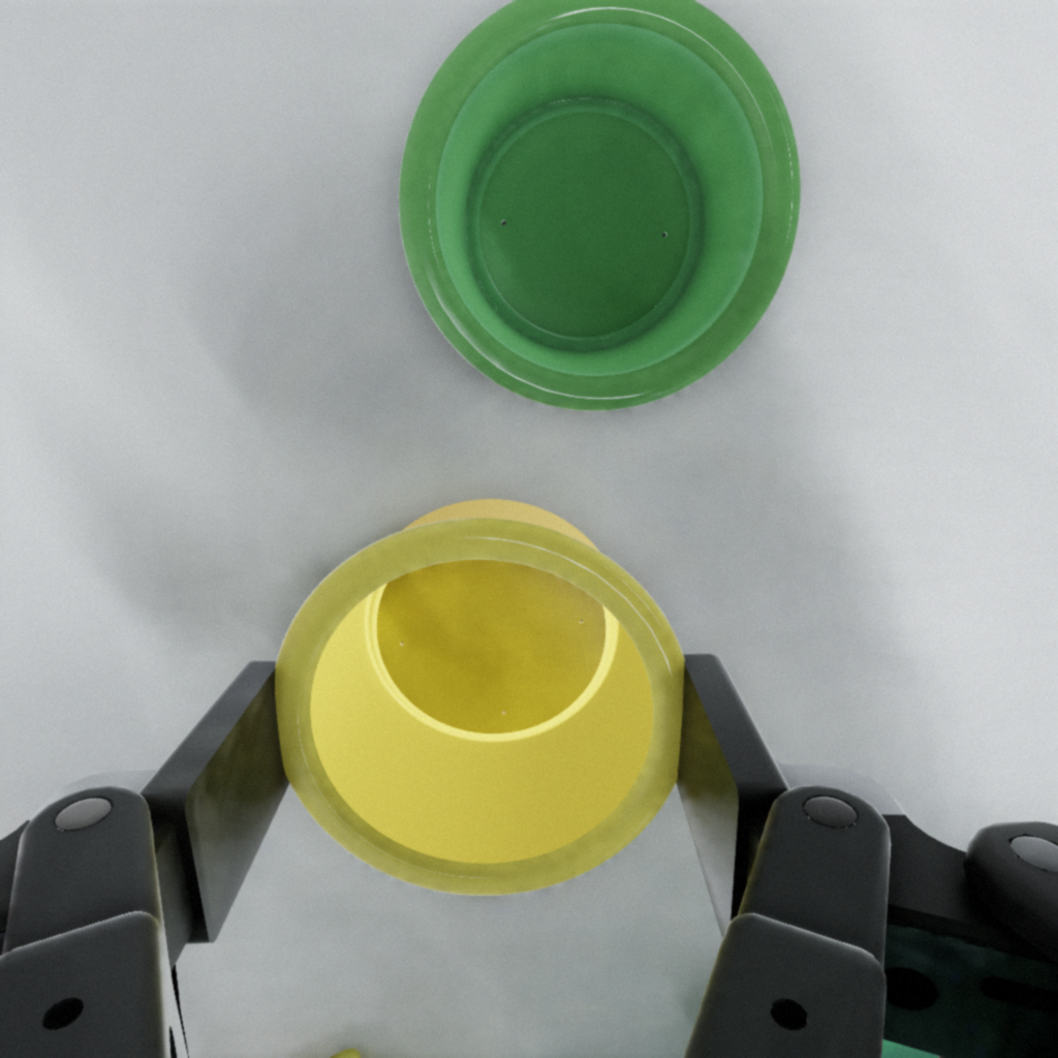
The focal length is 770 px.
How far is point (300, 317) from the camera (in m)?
0.145
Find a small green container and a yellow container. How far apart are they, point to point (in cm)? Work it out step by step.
Small green container: at (567, 135), depth ≈ 13.0 cm
Yellow container: at (361, 768), depth ≈ 13.5 cm
Offset across the image ≈ 11.4 cm
Depth offset = 13.5 − 13.0 = 0.5 cm
Straight-line distance = √(offset across the image² + depth offset²) = √(11.4² + 0.5²) = 11.4 cm
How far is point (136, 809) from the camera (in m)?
0.081
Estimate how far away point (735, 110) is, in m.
0.105
